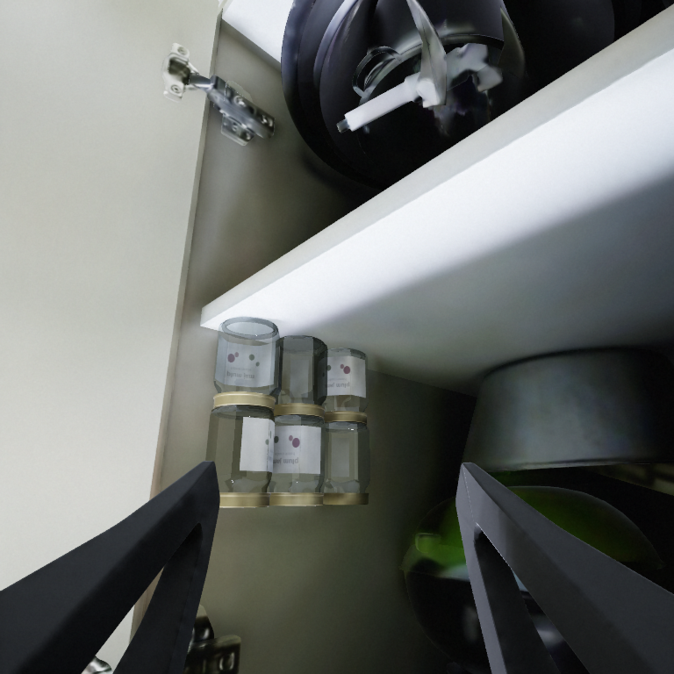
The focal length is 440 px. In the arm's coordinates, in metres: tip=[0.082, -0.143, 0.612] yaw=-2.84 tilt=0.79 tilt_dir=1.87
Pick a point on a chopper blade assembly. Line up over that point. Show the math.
Chopper blade assembly: at (448, 68)
Going straight down, the gripper lands: above the image
Error right in the image ≈ 0.086 m
Error up in the image ≈ -0.141 m
Image right, in the arm's axes = (cos(yaw), sin(yaw)) = (cos(-2.84), sin(-2.84)) = (-0.955, -0.297)
Image up, in the arm's axes = (-sin(yaw), cos(yaw)) = (0.297, -0.955)
Move = error right × image right + error up × image up = 0.086 × (-0.955, -0.297) + (-0.141) × (0.297, -0.955) = (-0.124, 0.109) m
Target = tip + move = (0.082, -0.143) + (-0.124, 0.109) = (-0.042, -0.034) m
Distance to move = √((-0.124)² + 0.109²) = 0.165 m
Lined up before moving (within 0.02 m)? 0.165 ≥ 0.02, so no
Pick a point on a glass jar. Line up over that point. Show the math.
Glass jar: at (229, 432)
Going straight down, the gripper lands: above the image
Error right in the image ≈ -0.079 m
Error up in the image ≈ -0.195 m
Image right, in the arm's axes = (cos(yaw), sin(yaw)) = (cos(-2.84), sin(-2.84)) = (-0.955, -0.297)
Image up, in the arm's axes = (-sin(yaw), cos(yaw)) = (0.297, -0.955)
Move = error right × image right + error up × image up = -0.079 × (-0.955, -0.297) + (-0.195) × (0.297, -0.955) = (0.018, 0.210) m
Target = tip + move = (0.082, -0.143) + (0.018, 0.210) = (0.100, 0.067) m
Distance to move = √(0.018² + 0.210²) = 0.211 m
Lined up before moving (within 0.02 m)? 0.211 ≥ 0.02, so no
